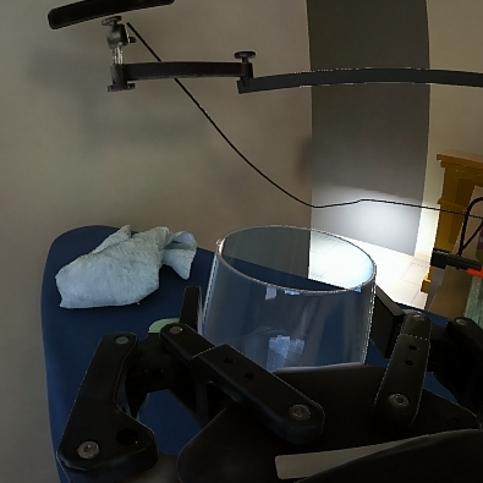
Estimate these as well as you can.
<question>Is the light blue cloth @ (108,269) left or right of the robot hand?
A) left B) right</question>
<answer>A) left</answer>
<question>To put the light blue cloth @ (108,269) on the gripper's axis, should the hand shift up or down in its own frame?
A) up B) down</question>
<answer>B) down</answer>
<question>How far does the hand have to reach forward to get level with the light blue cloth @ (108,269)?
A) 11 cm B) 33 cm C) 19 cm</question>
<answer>A) 11 cm</answer>
